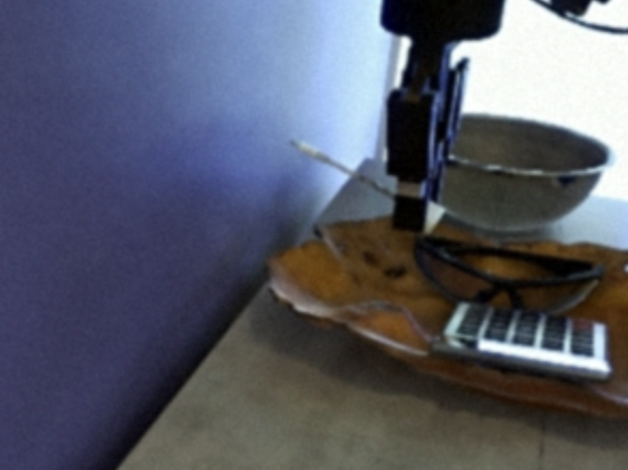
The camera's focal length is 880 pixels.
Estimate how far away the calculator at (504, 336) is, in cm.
54.3
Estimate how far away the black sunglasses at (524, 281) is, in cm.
62.6
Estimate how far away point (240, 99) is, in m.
0.62
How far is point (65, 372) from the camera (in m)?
0.43
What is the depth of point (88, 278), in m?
0.44
